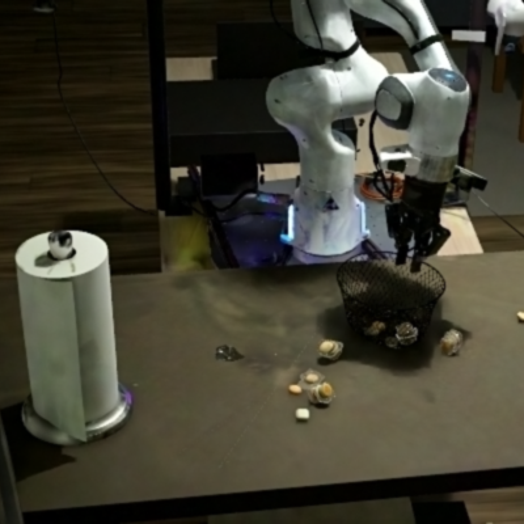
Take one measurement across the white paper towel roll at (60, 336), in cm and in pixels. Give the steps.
Real span: about 13.6 cm
Opposite edges: (24, 339), (113, 333)
Span in the image = sqrt((113 - 24)^2 + (339 - 333)^2) = 89 px
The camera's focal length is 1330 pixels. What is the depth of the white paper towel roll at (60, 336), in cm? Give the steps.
Distance from the camera = focal length * real span / span in the image = 1330 * 13.6 / 89 = 203.2 cm
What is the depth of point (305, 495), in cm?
207.6
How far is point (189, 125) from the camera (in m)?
3.11
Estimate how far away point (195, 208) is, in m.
2.90
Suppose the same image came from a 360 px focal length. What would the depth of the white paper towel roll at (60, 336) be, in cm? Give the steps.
Distance from the camera = focal length * real span / span in the image = 360 * 13.6 / 89 = 55.0 cm
